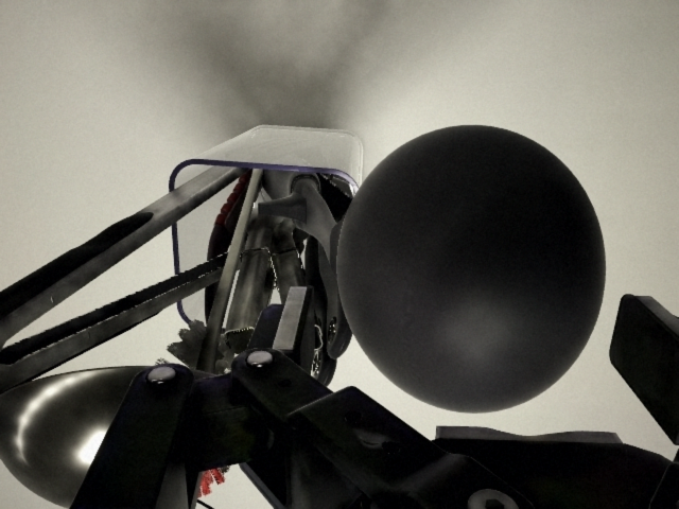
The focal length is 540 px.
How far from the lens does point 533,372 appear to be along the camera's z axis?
15.2 centimetres

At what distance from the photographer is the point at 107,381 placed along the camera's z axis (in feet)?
0.563

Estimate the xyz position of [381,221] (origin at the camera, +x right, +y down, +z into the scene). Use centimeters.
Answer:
(1.2, -1.0, 15.8)

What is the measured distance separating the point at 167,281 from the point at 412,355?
7.30 inches

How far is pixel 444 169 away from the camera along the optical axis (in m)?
0.152

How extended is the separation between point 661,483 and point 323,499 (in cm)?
5.5

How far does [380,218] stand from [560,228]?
49 millimetres

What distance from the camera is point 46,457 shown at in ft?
0.560

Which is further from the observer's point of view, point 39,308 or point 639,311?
point 39,308

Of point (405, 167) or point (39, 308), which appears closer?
point (405, 167)

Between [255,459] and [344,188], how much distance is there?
33.4cm

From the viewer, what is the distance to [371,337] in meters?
0.167

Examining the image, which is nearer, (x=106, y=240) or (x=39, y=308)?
(x=39, y=308)

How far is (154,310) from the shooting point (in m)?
0.271

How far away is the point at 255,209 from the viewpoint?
0.421 m

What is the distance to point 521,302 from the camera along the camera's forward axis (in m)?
0.141

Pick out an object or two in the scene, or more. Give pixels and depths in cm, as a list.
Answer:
- long utensil [104,325]: 24.0 cm
- black ladle [454,250]: 14.3 cm

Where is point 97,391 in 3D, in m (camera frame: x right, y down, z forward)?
(-0.076, 0.043, 0.170)
